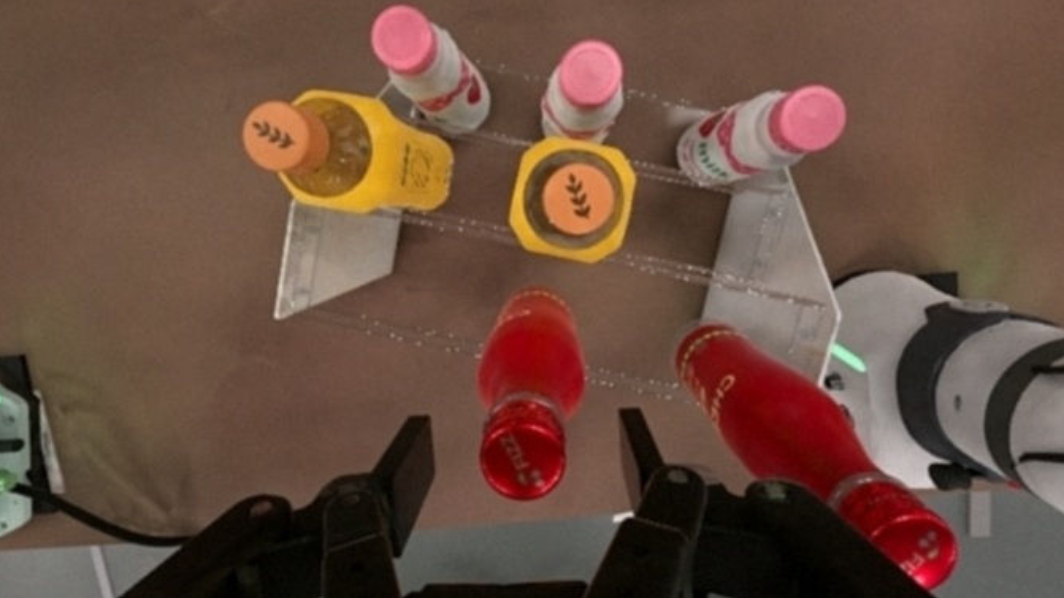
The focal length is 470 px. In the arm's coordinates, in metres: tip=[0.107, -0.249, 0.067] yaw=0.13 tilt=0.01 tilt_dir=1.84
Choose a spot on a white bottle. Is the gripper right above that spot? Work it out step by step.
White bottle: pixel (714, 141)
Spot straight below the gripper: (539, 318)
Error right in the image ~ 0.150 m
Error up in the image ~ 0.119 m
Image right, in the arm's axes = (cos(yaw), sin(yaw)) = (cos(0.13), sin(0.13)) = (0.992, 0.130)
Image up, in the arm's axes = (-sin(yaw), cos(yaw)) = (-0.130, 0.992)
Move = error right * image right + error up * image up = 0.150 * (0.992, 0.130) + 0.119 * (-0.130, 0.992) = (0.133, 0.138) m
Goal = tip + move = (0.107, -0.249) + (0.133, 0.138) = (0.240, -0.111) m
Distance to move = sqrt(0.133**2 + 0.138**2) = 0.192 m
Lined up (within 0.02 m)? 0.192 >= 0.02, so no
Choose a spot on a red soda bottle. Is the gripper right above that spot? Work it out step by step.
Red soda bottle: pixel (776, 405)
Spot straight below the gripper: (539, 318)
Error right in the image ~ 0.101 m
Error up in the image ~ -0.014 m
Image right, in the arm's axes = (cos(yaw), sin(yaw)) = (cos(0.13), sin(0.13)) = (0.992, 0.130)
Image up, in the arm's axes = (-sin(yaw), cos(yaw)) = (-0.130, 0.992)
Move = error right * image right + error up * image up = 0.101 * (0.992, 0.130) + (-0.014) * (-0.130, 0.992) = (0.102, -0.001) m
Goal = tip + move = (0.107, -0.249) + (0.102, -0.001) = (0.209, -0.250) m
Distance to move = sqrt(0.102**2 + (-0.001)**2) = 0.102 m
Lined up (within 0.02 m)? 0.102 >= 0.02, so no
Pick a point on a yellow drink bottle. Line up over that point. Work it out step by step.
Yellow drink bottle: pixel (351, 167)
Spot straight below the gripper: (539, 318)
Error right in the image ~ -0.085 m
Error up in the image ~ 0.102 m
Image right, in the arm's axes = (cos(yaw), sin(yaw)) = (cos(0.13), sin(0.13)) = (0.992, 0.130)
Image up, in the arm's axes = (-sin(yaw), cos(yaw)) = (-0.130, 0.992)
Move = error right * image right + error up * image up = -0.085 * (0.992, 0.130) + 0.102 * (-0.130, 0.992) = (-0.098, 0.090) m
Goal = tip + move = (0.107, -0.249) + (-0.098, 0.090) = (0.009, -0.159) m
Distance to move = sqrt((-0.098)**2 + 0.090**2) = 0.133 m
Lined up already (within 0.02 m)? 0.133 >= 0.02, so no
